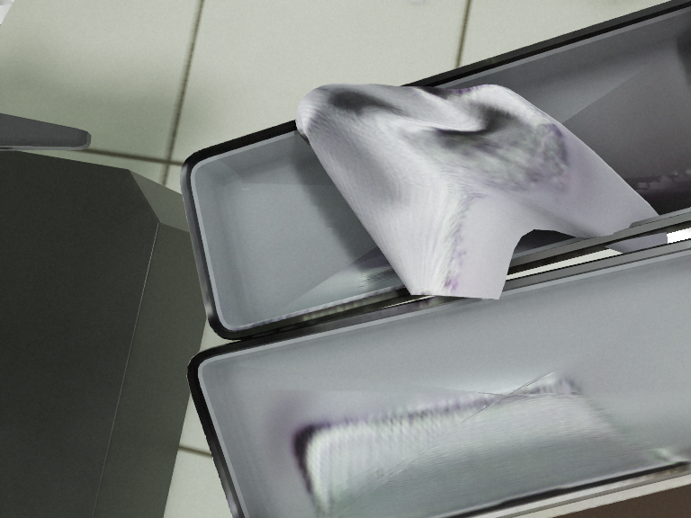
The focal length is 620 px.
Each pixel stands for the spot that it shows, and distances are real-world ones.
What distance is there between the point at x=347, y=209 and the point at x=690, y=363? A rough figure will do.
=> About 11 centimetres apart.
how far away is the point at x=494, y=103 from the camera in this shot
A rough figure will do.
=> Somewhere near 17 centimetres.
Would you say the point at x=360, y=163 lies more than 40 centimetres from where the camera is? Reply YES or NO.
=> NO.
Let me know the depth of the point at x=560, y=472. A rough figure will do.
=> 18 centimetres.
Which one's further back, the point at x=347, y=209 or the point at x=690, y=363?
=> Probably the point at x=347, y=209.
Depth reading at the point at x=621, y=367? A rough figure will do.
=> Roughly 18 centimetres.
